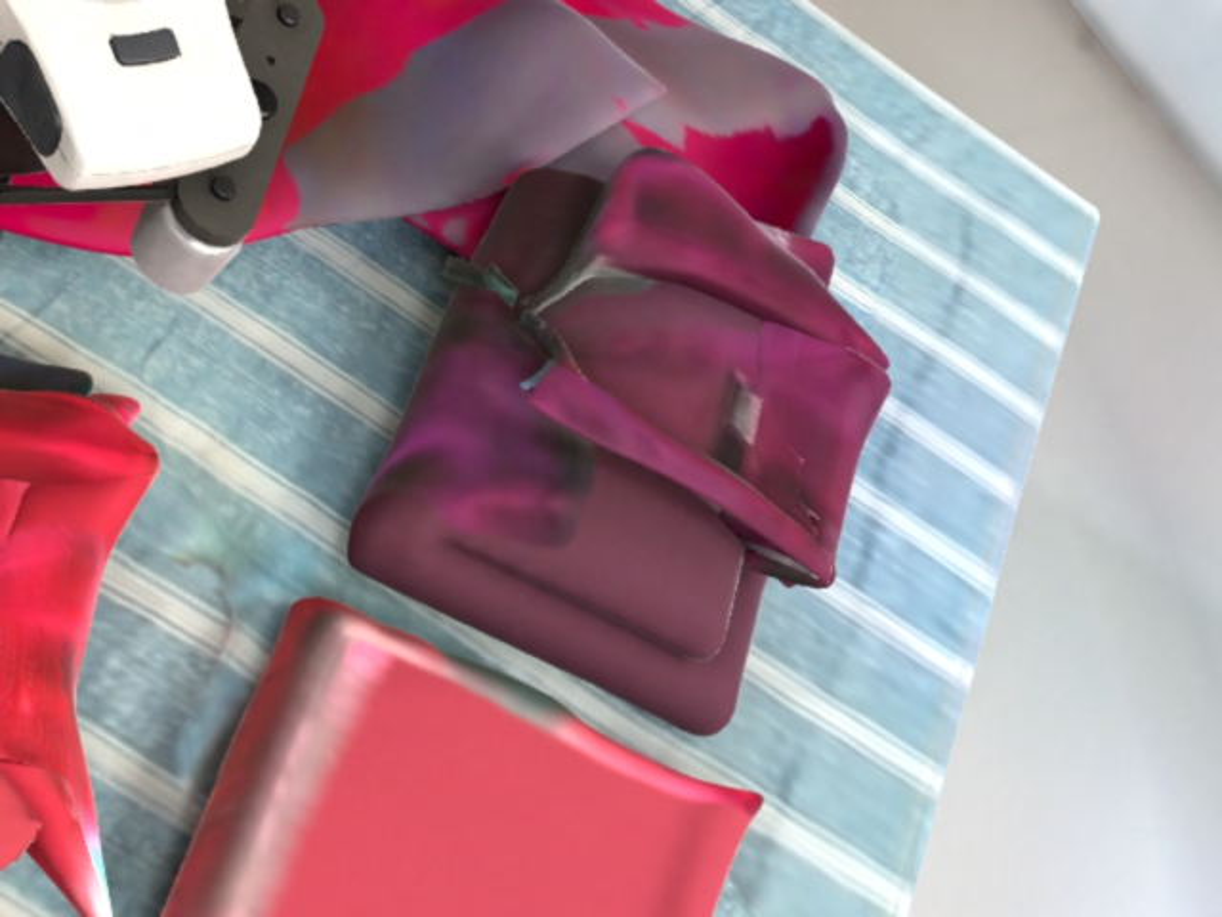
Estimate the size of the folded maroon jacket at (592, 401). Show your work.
Real span ≈ 21.5 cm
Edge pixels: (439, 326), (843, 523)
Span in pixels = √((843 − 439)² + (523 − 326)²) = 449 px
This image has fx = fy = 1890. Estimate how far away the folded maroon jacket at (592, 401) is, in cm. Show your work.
Distance from the camera = focal length × real span / span in pixels = 1890 × 21.5 / 449 = 90.5 cm
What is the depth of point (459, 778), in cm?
77.2
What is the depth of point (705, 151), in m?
1.097
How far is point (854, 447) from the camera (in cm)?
92.8
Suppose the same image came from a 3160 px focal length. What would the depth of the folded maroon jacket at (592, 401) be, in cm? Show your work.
Distance from the camera = focal length × real span / span in pixels = 3160 × 21.5 / 449 = 151.3 cm
